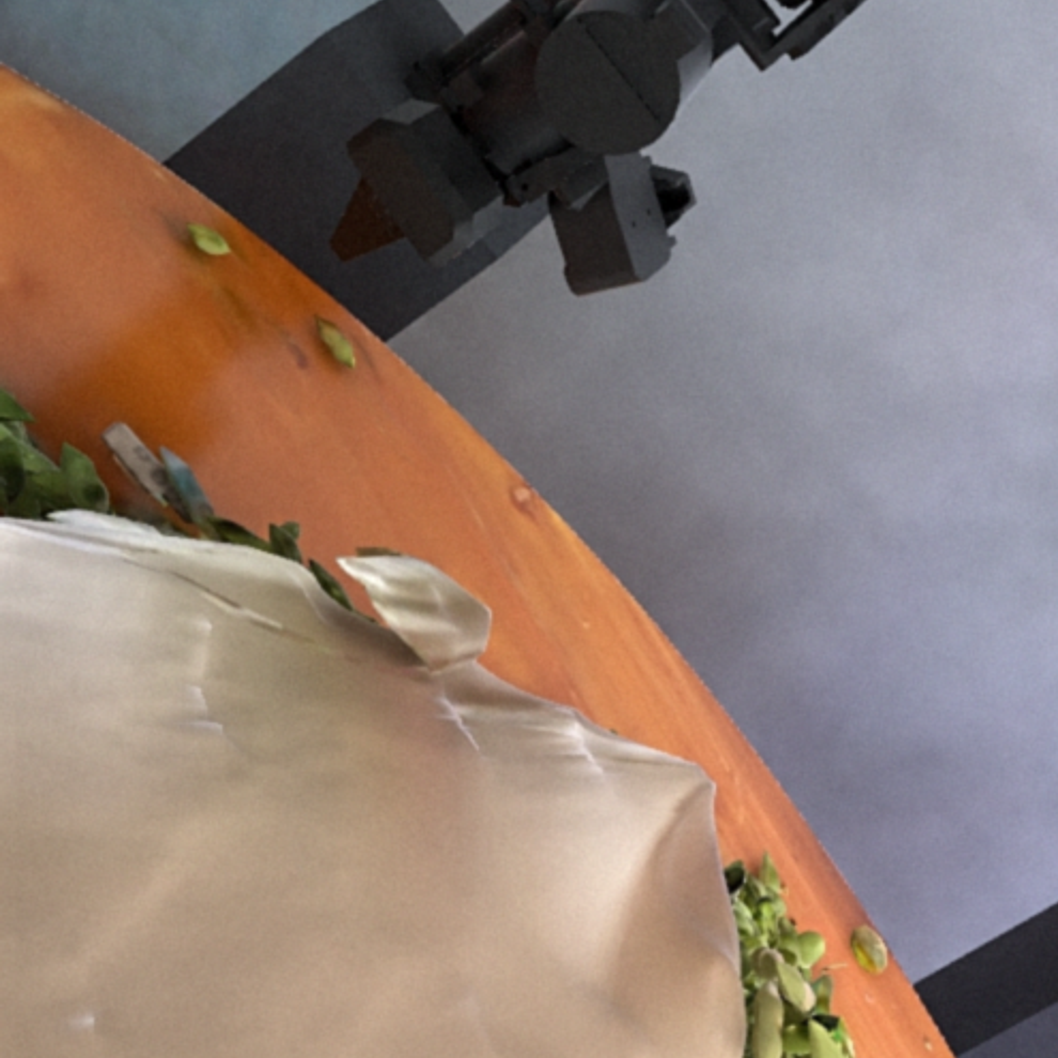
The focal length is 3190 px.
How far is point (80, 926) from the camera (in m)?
0.906
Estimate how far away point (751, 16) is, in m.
1.247
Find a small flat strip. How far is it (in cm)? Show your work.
Location: (142, 460)
Edges: (109, 426), (192, 523)
Size in pixels = sqrt((192 - 109)^2 + (523 - 426)^2) = 128 px
Actual size: about 4.9 cm
Distance from the camera = focal length * actual size / size in pixels = 3190 * 4.9 / 128 = 122.1 cm
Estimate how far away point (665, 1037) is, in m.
1.089
